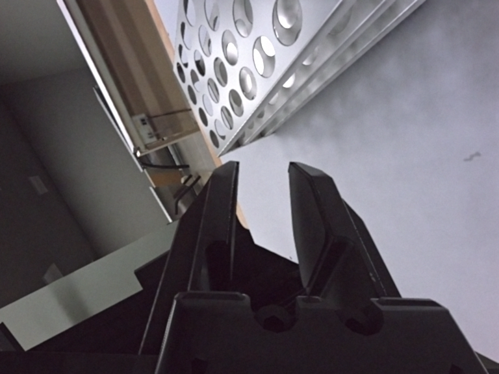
Operator: How far forward along the approach axis does the silver metal tube rack near (318, 41) sit relative to the gripper's fingertips? Use centimetres.
Robot: 2.1
Operator: How far do the fingertips need to slide left or right to match up with the point at (280, 78)? Use centimetres.
Robot: 0.7 to the right
Operator: hmm, the silver metal tube rack near (318, 41)... left of my hand or right?
Robot: right
Operator: Sideways distance, fingertips to the point at (380, 47)? Use centimetres.
Robot: 6.9 to the right
Operator: Along the gripper's pointing direction, how far is the fingertip plane from the point at (280, 78)? Use centimetres.
Robot: 3.3
Operator: In the left-right direction, how far is the point at (434, 167) from the fingers? Use centimetres.
Robot: 10.4 to the right
